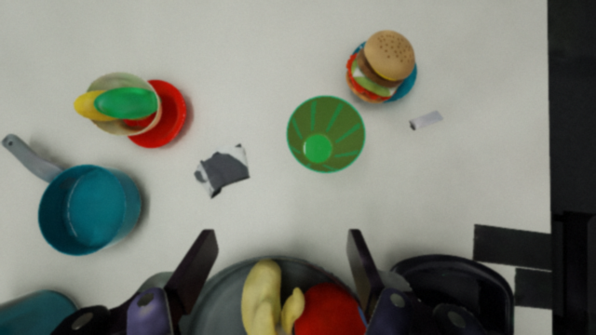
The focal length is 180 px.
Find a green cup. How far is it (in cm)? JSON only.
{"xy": [336, 123], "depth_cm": 21.9}
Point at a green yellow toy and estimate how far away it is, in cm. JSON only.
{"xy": [134, 105], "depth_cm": 21.8}
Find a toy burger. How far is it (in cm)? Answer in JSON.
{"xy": [372, 77], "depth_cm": 21.0}
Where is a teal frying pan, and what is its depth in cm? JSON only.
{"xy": [82, 216], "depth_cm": 24.9}
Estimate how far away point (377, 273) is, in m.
0.084
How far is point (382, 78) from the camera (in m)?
0.209
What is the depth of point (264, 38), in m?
0.272
